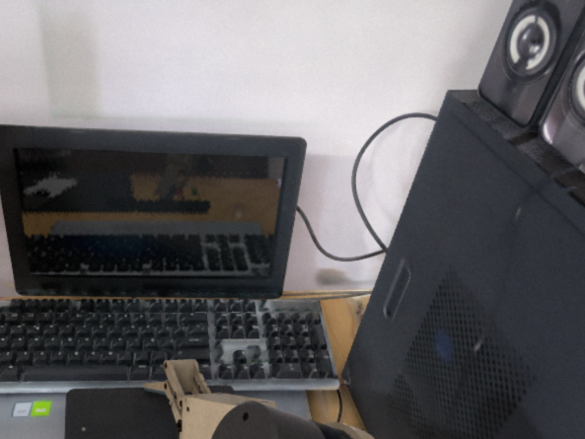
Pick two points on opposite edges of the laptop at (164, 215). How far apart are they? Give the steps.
Physical size ~ 36.2 cm
Edges: (2, 209), (293, 221)
Size in pixels = sqrt((293 - 2)**2 + (221 - 209)**2) = 291 px
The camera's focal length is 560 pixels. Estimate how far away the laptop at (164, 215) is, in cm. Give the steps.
Distance from the camera = focal length * physical size / size in pixels = 560 * 36.2 / 291 = 69.7 cm
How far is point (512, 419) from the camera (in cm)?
41.8
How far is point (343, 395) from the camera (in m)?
0.691
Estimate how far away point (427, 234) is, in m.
0.514
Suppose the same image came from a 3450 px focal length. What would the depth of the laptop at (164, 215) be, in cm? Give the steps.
Distance from the camera = focal length * physical size / size in pixels = 3450 * 36.2 / 291 = 429.2 cm
